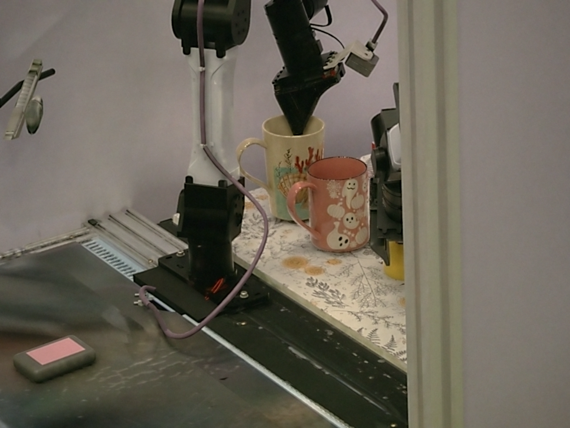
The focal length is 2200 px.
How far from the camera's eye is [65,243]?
3.28 meters

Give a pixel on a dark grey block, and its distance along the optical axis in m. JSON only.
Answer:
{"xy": [50, 363], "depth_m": 2.896}

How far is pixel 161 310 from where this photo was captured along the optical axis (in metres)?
3.08

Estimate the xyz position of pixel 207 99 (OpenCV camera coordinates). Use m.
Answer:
(-0.107, -0.157, 3.025)

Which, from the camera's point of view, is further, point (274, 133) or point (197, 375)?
point (274, 133)

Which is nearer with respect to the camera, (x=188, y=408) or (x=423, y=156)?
(x=423, y=156)

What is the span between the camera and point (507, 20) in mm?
2026

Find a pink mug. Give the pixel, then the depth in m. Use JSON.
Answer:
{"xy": [333, 230], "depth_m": 3.185}

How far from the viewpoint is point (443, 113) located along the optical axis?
2016mm

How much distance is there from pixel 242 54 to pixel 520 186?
1.36 m

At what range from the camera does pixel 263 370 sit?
289.2 cm

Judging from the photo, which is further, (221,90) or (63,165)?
(63,165)

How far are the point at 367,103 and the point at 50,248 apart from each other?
2.037ft

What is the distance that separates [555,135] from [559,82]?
0.05 metres

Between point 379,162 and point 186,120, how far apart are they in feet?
2.00

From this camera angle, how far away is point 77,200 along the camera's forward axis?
3334 millimetres

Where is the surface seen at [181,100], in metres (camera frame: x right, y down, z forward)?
(-0.158, -0.174, 3.379)

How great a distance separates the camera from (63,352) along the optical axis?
114.94 inches

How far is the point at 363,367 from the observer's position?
289.3cm
